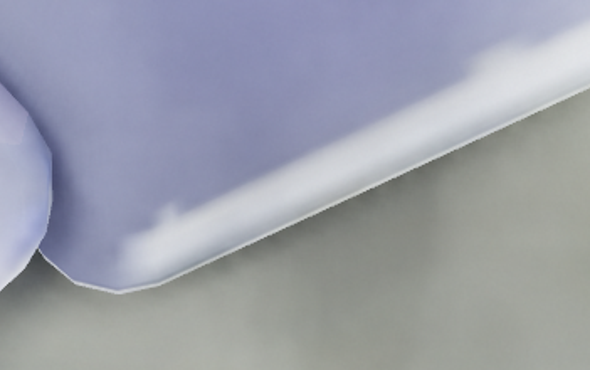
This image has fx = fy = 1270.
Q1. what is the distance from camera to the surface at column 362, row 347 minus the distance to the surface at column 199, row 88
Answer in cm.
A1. approx. 3.6 cm

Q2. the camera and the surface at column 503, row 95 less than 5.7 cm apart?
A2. nope

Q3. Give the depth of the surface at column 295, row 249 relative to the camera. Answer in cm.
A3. approx. 14.3 cm

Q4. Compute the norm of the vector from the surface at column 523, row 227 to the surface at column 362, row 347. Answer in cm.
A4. approx. 2.5 cm

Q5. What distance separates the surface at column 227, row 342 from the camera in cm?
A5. approx. 15.1 cm

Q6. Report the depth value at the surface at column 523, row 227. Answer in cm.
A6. approx. 14.2 cm

